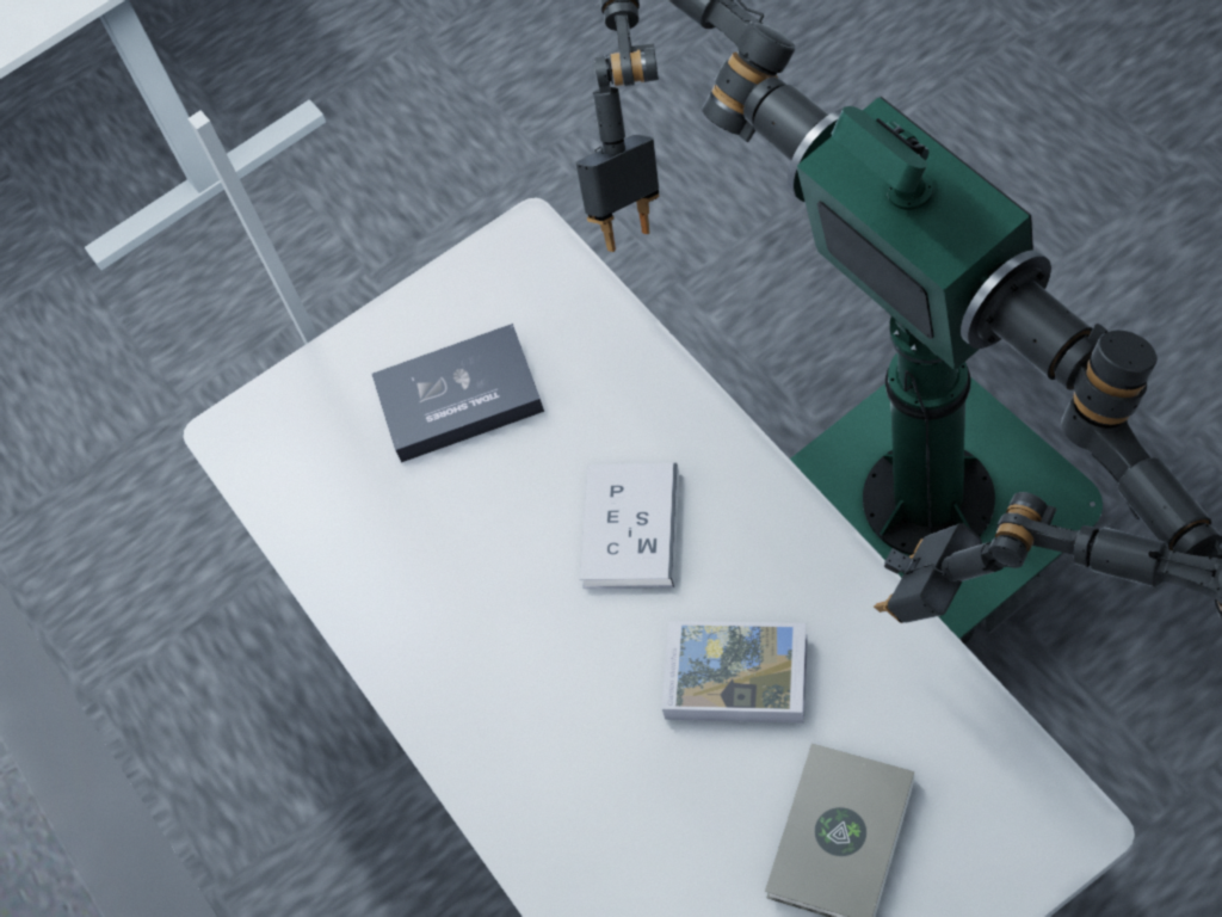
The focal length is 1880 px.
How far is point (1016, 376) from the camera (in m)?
3.999
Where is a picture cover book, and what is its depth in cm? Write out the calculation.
Position in the image: (754, 660)
Edge pixels: (664, 669), (806, 673)
Apparent span = √((806 - 664)² + (673 - 669)²) = 142 px
True span ≈ 22.2 cm
Depth = focal length × true span / apparent span = 1880 × 22.2 / 142 = 293.9 cm
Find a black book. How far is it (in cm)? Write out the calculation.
Position in the image: (433, 417)
Edge pixels: (385, 418), (528, 367)
Apparent span = √((528 - 385)² + (418 - 367)²) = 152 px
True span ≈ 26.4 cm
Depth = focal length × true span / apparent span = 1880 × 26.4 / 152 = 326.5 cm
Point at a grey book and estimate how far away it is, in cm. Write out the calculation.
Position in the image: (837, 879)
Edge pixels: (817, 913), (862, 757)
Apparent span = √((862 - 817)² + (913 - 757)²) = 162 px
True span ≈ 24.7 cm
Depth = focal length × true span / apparent span = 1880 × 24.7 / 162 = 286.6 cm
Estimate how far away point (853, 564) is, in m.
3.045
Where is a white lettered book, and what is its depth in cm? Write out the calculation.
Position in the image: (618, 499)
Edge pixels: (626, 588), (632, 463)
Apparent span = √((632 - 626)² + (588 - 463)²) = 125 px
True span ≈ 21.9 cm
Depth = focal length × true span / apparent span = 1880 × 21.9 / 125 = 329.4 cm
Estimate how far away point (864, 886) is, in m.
2.743
